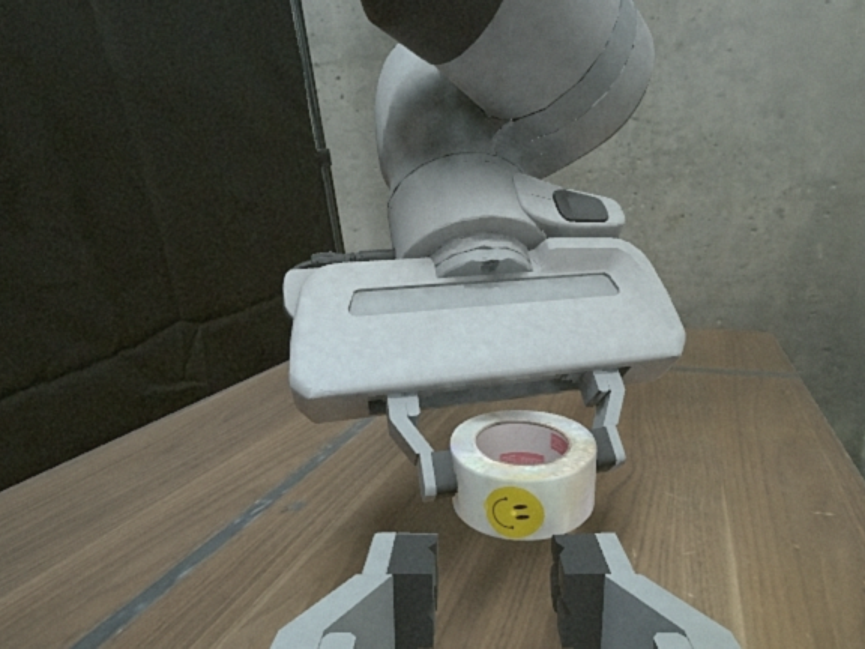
| the white roll seen at column 533, row 442 L-R distance from jaws | Right by 2.6 cm |
| gripper advance to level with the yellow smiley sticker seen at column 509, row 522 | 7.9 cm |
| shift to point the gripper at the surface at column 557, row 101 | Right by 4.0 cm, up by 14.2 cm |
| finger-to-surface at column 626, row 355 gap | 15.9 cm |
